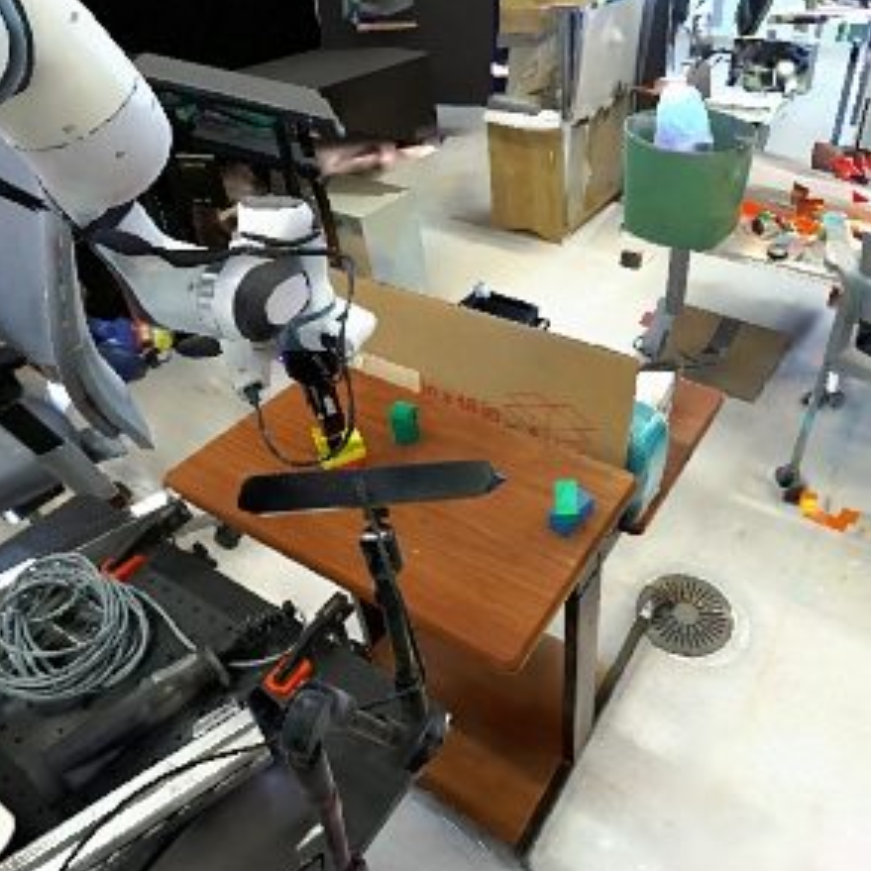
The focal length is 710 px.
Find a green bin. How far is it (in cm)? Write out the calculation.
Location: (679, 197)
Endpoints: (691, 86), (691, 249)
Size in the image = 249 − 86 = 163 px
Real size ≈ 40.8 cm
Depth = focal length × real size / size in the image = 710 × 40.8 / 163 = 177.7 cm
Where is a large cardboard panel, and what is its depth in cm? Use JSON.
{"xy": [441, 340], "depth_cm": 113.5}
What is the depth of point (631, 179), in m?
1.901
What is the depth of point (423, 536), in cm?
92.5
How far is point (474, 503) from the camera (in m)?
0.969
